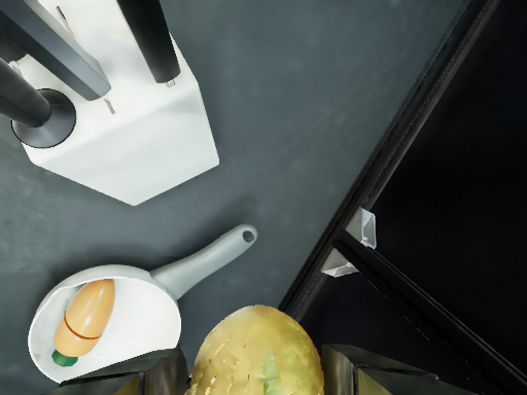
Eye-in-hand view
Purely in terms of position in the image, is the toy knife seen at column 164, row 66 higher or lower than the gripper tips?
higher
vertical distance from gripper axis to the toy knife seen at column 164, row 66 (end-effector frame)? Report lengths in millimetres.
92 up
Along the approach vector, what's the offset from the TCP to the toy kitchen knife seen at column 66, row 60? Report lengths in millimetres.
19
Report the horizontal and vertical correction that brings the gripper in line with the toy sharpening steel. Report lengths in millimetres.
77 to the left, 73 up
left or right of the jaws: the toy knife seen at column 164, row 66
left
